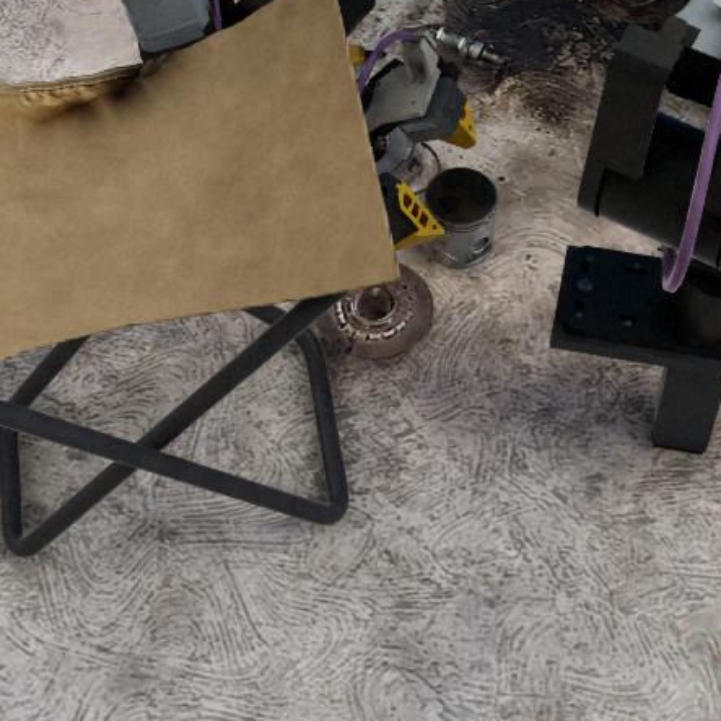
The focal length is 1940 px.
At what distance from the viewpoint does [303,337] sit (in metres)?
1.50

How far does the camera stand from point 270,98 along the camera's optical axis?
50.27 inches

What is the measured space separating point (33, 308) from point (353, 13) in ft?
1.11

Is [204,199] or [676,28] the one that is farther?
[204,199]

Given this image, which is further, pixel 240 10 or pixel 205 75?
pixel 240 10

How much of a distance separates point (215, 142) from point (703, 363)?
363mm

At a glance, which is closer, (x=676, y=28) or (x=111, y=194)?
(x=676, y=28)

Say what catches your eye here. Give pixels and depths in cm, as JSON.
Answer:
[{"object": "tan folding camp stool", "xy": [267, 191], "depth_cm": 124.9}, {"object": "piston", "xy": [463, 235], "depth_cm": 151.4}, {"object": "spark plug", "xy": [474, 46], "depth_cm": 165.3}]

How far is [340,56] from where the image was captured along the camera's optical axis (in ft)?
4.07

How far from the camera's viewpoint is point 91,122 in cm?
130.3

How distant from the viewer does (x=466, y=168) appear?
1.53 meters

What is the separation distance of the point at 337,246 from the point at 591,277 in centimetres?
23.5

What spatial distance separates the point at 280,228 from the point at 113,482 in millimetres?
233

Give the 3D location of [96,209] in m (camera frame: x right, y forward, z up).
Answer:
(-0.173, 1.272, 0.099)

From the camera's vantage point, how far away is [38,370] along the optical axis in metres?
1.45

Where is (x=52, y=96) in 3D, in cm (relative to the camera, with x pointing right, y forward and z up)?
(-20.8, 130.7, 17.8)

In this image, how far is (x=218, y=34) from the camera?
1.32 meters

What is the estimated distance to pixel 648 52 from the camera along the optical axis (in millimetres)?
931
